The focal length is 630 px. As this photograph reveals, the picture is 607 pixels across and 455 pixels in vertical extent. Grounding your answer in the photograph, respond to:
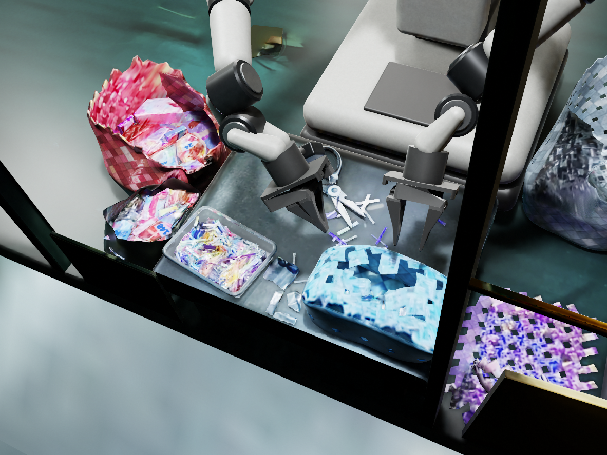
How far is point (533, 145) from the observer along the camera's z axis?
134.0cm

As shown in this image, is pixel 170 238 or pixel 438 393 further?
pixel 170 238

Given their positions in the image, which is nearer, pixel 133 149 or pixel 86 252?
pixel 86 252

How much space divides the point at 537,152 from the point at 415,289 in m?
0.538

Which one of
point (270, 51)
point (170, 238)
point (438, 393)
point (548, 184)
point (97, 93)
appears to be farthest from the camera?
point (270, 51)

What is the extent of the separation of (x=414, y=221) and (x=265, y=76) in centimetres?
74.0

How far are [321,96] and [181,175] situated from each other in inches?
13.27

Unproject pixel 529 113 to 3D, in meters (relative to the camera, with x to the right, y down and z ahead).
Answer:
(0.452, -0.228, 1.271)

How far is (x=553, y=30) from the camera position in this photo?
2.581ft

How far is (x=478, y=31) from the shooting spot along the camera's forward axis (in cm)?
120.5

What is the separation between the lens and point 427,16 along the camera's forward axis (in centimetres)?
121.4

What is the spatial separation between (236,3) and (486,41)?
0.367m

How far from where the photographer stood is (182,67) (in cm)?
174.1

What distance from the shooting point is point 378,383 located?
1.196m

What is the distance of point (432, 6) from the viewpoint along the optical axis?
1.191 m

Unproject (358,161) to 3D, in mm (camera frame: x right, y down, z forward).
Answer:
(107, -127, 1229)

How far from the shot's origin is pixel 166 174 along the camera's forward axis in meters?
1.306
